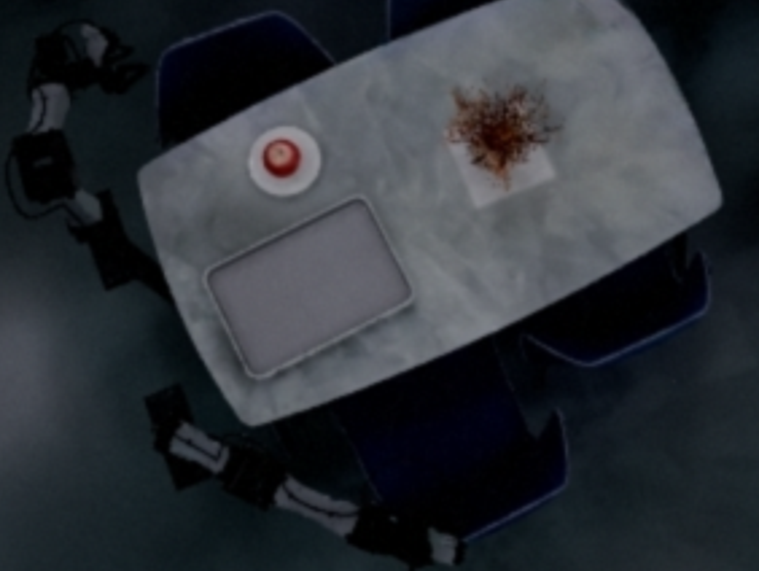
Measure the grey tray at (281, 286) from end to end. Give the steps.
Physical size ~ 39.4 cm
Edge pixels: (226, 328), (392, 245)
Size in the image = sqrt((392 - 226)**2 + (328 - 245)**2) = 186 px
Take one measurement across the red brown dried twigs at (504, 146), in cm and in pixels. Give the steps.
Physical size ~ 15.1 cm
Edge pixels: (503, 101), (506, 172)
Size in the image = sqrt((506 - 503)**2 + (172 - 101)**2) = 71 px
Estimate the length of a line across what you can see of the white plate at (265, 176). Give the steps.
Physical size ~ 15.4 cm
Edge pixels: (259, 185), (309, 136)
Size in the image = sqrt((309 - 259)**2 + (185 - 136)**2) = 70 px
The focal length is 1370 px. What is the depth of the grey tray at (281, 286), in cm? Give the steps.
Distance = focal length * physical size / size in the image = 1370 * 39.4 / 186 = 290.2 cm
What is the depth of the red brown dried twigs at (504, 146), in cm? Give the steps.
Distance = focal length * physical size / size in the image = 1370 * 15.1 / 71 = 291.4 cm
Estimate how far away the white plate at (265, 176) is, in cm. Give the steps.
Distance = focal length * physical size / size in the image = 1370 * 15.4 / 70 = 301.4 cm
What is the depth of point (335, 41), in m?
3.881
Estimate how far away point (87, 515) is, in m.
3.541
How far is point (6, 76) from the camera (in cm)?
382.7
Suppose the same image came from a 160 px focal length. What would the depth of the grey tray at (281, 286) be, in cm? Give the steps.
Distance = focal length * physical size / size in the image = 160 * 39.4 / 186 = 33.9 cm
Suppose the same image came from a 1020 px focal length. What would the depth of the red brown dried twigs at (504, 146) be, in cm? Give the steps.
Distance = focal length * physical size / size in the image = 1020 * 15.1 / 71 = 216.9 cm
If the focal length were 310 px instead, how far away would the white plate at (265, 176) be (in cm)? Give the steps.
Distance = focal length * physical size / size in the image = 310 * 15.4 / 70 = 68.2 cm
